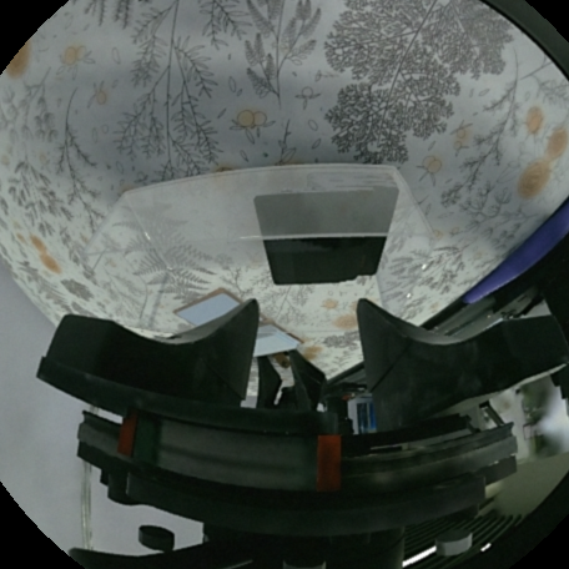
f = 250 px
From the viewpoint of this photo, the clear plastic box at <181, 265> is 21.9 centimeters away.
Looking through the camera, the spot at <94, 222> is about 17.6 centimeters away.
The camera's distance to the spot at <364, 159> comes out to 13.2 centimeters.
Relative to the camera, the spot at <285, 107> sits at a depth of 11.0 centimeters.
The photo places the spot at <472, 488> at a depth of 1.7 centimeters.
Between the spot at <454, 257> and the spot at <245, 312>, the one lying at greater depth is the spot at <454, 257>.
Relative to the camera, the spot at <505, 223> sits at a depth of 15.5 centimeters.
